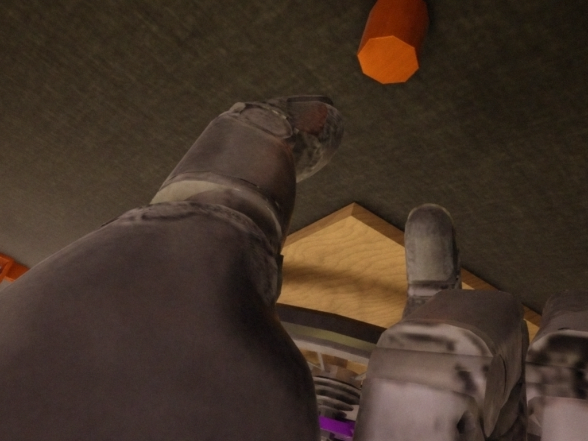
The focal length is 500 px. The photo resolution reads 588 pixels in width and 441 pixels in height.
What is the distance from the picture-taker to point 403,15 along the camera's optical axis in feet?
0.456

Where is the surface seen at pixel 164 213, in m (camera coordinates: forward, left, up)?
(0.066, 0.017, 0.001)

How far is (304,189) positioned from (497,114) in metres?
0.105

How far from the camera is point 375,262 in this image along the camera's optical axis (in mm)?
281

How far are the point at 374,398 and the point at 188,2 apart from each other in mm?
153

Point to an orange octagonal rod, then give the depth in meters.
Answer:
(386,58), 0.141 meters

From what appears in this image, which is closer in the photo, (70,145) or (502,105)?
(502,105)

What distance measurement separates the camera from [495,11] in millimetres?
142

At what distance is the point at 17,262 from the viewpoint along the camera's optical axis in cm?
55.5

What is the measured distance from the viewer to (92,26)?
0.193 m

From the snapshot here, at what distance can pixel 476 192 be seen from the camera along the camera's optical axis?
21.7 cm

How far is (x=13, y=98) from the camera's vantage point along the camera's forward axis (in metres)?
0.256

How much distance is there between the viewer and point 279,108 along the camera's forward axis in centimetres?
10.5

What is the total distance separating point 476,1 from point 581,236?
5.20 inches

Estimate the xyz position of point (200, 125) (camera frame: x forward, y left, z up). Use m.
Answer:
(0.231, 0.044, 0.044)

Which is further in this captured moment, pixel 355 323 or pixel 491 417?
pixel 355 323

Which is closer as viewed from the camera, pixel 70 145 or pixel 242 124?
pixel 242 124

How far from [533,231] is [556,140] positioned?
0.064 meters
